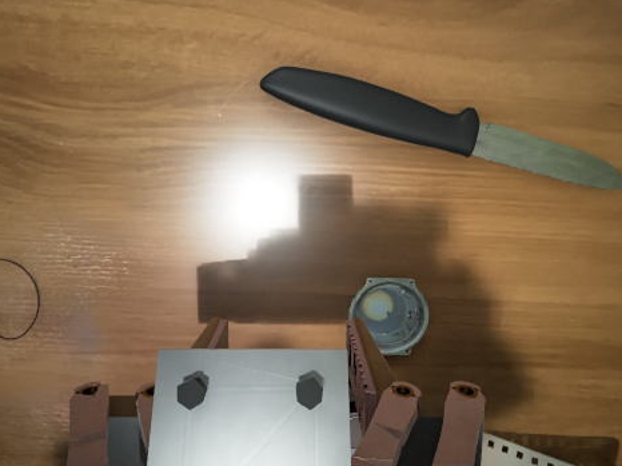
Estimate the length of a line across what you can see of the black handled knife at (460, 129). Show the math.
Actual size ≈ 19.2 cm
Endpoints: (260, 80), (617, 169)
Size in the image = √((617 − 260)² + (169 − 80)²) = 368 px
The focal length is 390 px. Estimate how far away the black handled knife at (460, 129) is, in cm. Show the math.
Distance = focal length × actual size / size in the image = 390 × 19.2 / 368 = 20.3 cm
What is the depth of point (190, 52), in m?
0.199
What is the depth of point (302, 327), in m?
0.218
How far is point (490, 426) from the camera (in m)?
0.227
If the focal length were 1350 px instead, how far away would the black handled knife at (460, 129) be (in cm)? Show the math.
Distance = focal length × actual size / size in the image = 1350 × 19.2 / 368 = 70.4 cm
